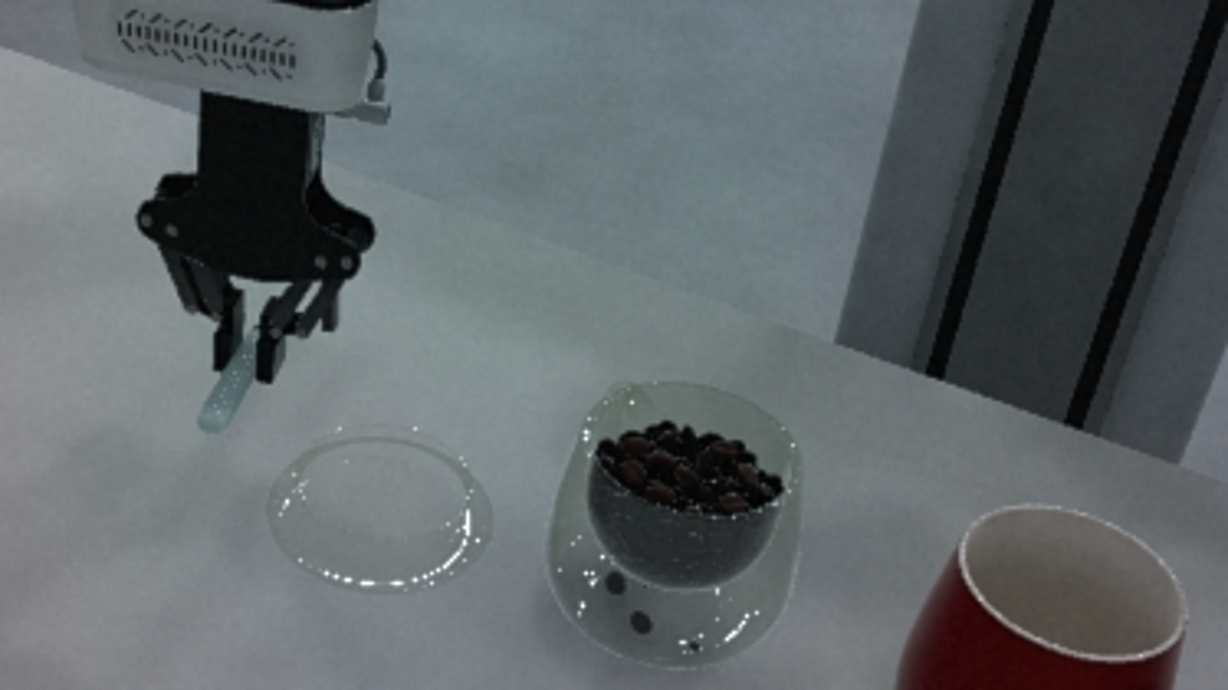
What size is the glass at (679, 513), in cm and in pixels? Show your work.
Real size ≈ 11.0 cm
Edges: (642, 663), (711, 388)
Size in pixels = sqrt((711 - 642)^2 + (663 - 388)^2) = 284 px
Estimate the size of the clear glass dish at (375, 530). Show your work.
Real size ≈ 9.1 cm
Edges: (265, 509), (492, 509)
Size in pixels = 492 - 265 = 227 px
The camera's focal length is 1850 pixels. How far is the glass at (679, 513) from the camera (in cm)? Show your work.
Distance from the camera = focal length * real size / size in pixels = 1850 * 11.0 / 284 = 71.7 cm
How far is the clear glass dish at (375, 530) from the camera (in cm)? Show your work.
Distance from the camera = focal length * real size / size in pixels = 1850 * 9.1 / 227 = 74.2 cm
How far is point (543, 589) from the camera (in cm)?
72.9
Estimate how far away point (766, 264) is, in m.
2.36
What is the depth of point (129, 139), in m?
0.99
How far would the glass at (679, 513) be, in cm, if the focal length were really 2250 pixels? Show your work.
Distance from the camera = focal length * real size / size in pixels = 2250 * 11.0 / 284 = 87.1 cm
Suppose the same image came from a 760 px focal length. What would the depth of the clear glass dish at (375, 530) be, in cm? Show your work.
Distance from the camera = focal length * real size / size in pixels = 760 * 9.1 / 227 = 30.5 cm
